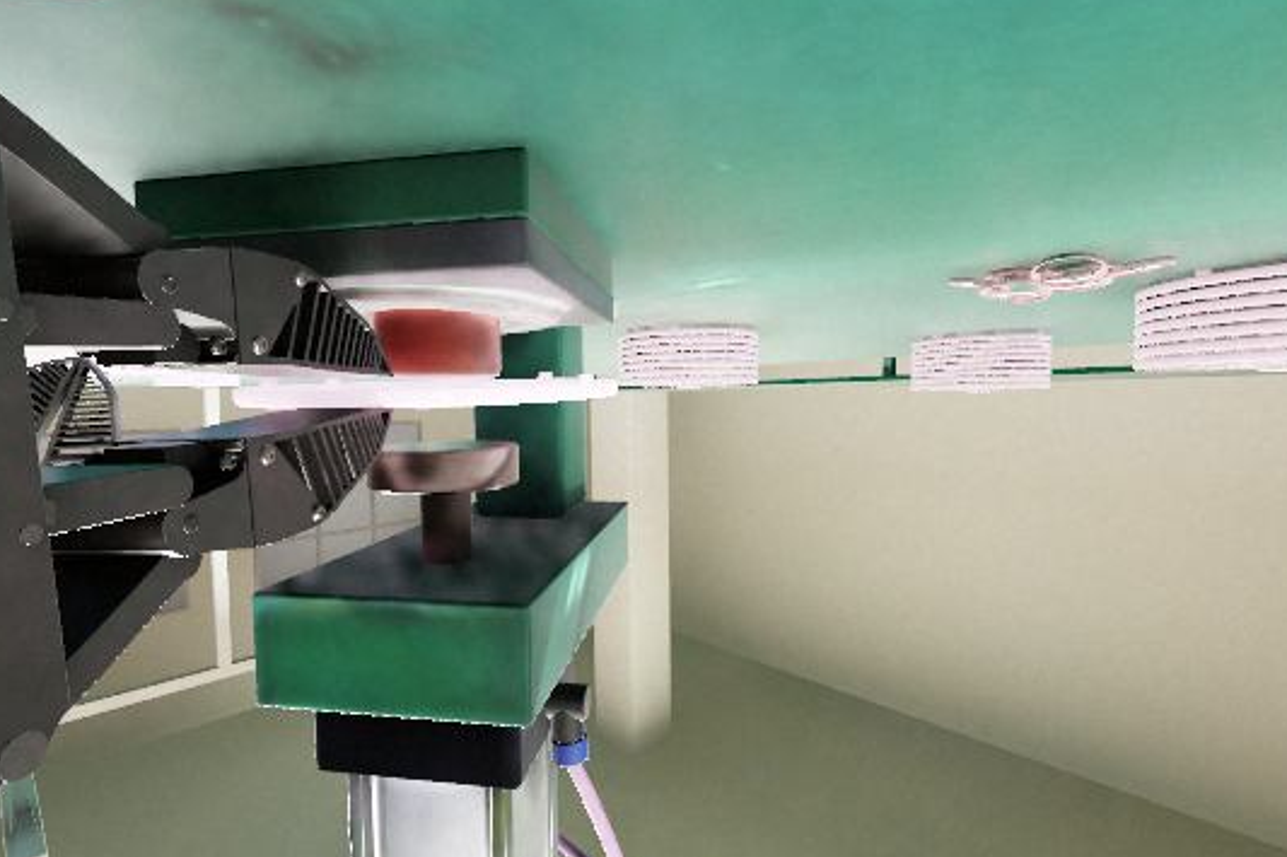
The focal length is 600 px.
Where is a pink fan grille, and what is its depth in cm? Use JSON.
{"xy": [281, 399], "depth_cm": 17.6}
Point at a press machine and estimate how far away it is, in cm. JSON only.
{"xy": [467, 655], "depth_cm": 19.2}
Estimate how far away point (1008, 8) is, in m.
0.108
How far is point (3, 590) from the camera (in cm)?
6.3
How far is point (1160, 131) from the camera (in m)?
0.159
